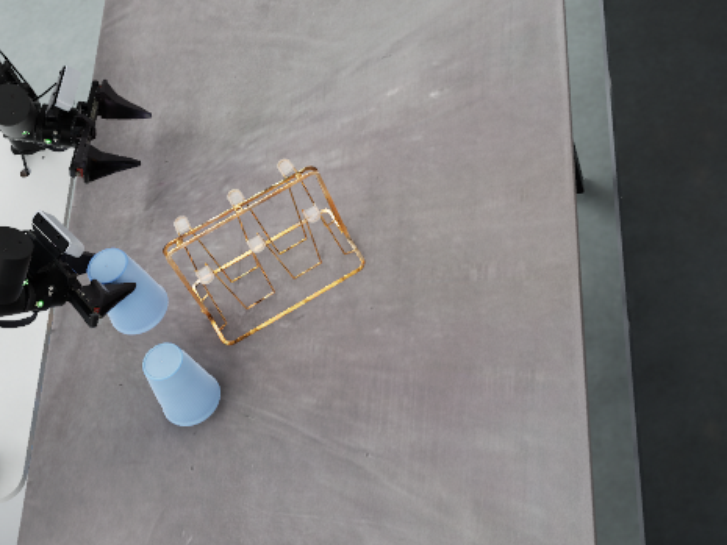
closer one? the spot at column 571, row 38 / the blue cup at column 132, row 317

the blue cup at column 132, row 317

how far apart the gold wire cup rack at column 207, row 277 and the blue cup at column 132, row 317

11 centimetres

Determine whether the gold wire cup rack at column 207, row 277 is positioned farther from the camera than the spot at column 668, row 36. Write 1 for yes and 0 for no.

0

